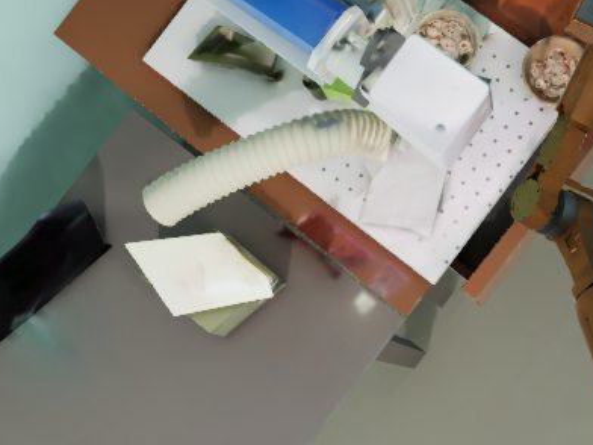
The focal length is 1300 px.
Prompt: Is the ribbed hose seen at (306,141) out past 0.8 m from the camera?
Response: Yes.

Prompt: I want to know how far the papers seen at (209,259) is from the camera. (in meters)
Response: 1.84 m.

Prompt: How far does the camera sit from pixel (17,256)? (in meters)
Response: 1.93 m.

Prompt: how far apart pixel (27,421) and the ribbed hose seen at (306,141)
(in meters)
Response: 0.62 m.

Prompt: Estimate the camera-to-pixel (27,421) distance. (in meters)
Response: 1.97 m.

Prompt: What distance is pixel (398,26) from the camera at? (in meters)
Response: 1.86 m.

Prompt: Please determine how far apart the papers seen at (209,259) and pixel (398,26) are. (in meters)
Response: 0.43 m.

